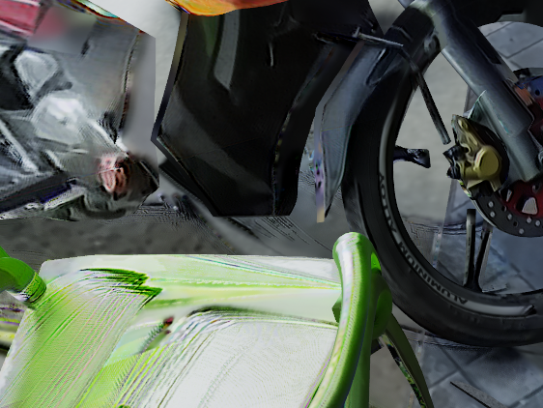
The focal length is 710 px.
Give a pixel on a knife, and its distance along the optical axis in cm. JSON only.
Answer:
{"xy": [498, 407], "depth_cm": 101.1}

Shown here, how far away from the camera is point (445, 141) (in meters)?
0.904

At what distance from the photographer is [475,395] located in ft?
3.370

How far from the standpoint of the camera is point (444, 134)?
35.65 inches

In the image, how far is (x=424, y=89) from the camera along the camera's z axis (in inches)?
36.04

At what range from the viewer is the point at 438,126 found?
910 mm

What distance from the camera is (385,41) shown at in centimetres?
89.3

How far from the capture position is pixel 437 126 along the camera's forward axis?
2.989 feet

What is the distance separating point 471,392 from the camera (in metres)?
1.032

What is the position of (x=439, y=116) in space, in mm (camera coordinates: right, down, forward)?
(215, -112, 913)
